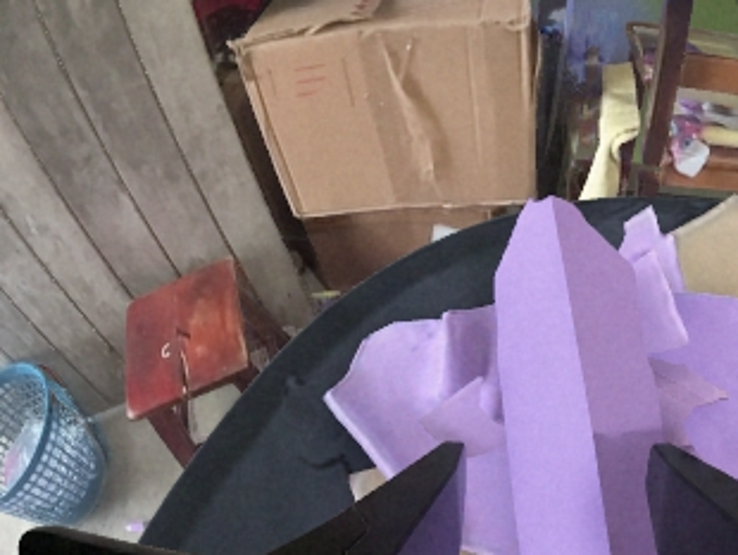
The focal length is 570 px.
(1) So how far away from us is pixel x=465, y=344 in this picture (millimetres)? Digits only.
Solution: 181
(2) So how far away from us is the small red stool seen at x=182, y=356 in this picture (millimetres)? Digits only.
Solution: 806
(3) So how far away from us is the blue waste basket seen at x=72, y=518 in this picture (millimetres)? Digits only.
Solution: 907
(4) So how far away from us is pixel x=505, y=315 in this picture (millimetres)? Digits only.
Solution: 164
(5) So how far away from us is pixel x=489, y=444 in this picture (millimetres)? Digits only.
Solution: 154
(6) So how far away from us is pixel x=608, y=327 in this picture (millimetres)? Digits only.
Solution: 139
